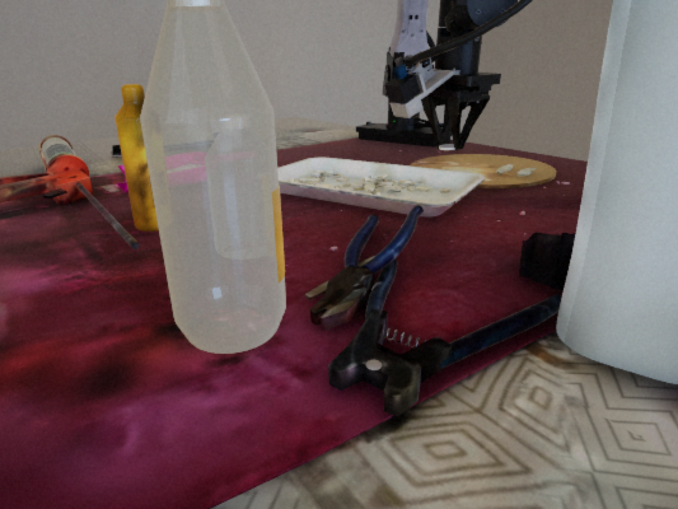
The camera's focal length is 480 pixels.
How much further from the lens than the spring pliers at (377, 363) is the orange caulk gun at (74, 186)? I'd say 35.3 centimeters.
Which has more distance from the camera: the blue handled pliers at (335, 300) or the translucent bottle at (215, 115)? The blue handled pliers, by depth.
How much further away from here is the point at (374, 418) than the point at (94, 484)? The point at (374, 418) sits 3.8 centimeters further back.
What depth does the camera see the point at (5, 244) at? Looks like 48.5 centimeters.
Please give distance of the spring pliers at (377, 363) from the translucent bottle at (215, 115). Best guess: 15.5 centimeters.
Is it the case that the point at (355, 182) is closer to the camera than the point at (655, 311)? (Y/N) N
